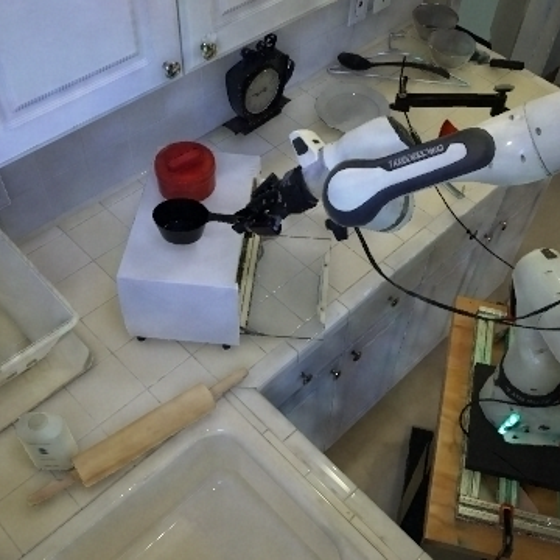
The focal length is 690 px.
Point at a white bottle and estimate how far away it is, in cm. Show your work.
Position in the image: (61, 445)
Endpoints: (20, 441), (74, 441)
Size in pixels = 74 - 20 = 54 px
Physical size ≈ 9.2 cm
Depth = focal length × physical size / size in pixels = 690 × 9.2 / 54 = 117.6 cm
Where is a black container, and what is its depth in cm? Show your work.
Position in the image: (170, 218)
Endpoints: (154, 220), (237, 220)
Size in pixels = 237 - 154 = 83 px
Physical size ≈ 15.4 cm
Depth = focal length × physical size / size in pixels = 690 × 15.4 / 83 = 128.0 cm
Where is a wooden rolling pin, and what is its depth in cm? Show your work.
Position in the image: (117, 444)
Endpoints: (28, 502), (248, 372)
Size in pixels = √((248 - 28)² + (502 - 372)²) = 256 px
Physical size ≈ 44.1 cm
Depth = focal length × physical size / size in pixels = 690 × 44.1 / 256 = 118.9 cm
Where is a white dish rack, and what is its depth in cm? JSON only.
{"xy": [2, 297], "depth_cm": 140.0}
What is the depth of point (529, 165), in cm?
95.4
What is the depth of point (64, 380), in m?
1.330
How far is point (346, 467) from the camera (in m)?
2.231
